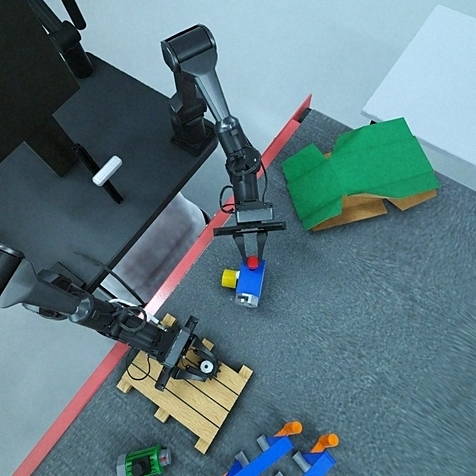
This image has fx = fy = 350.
the parcel depth - 35.2 inches
nearer item, the blue bracket located at (268, 457) vs the gearbox - The blue bracket
the parcel end-to-end length - 14.2 inches
the parcel breadth - 9.2 inches
estimated depth of the motor - 28.6 inches
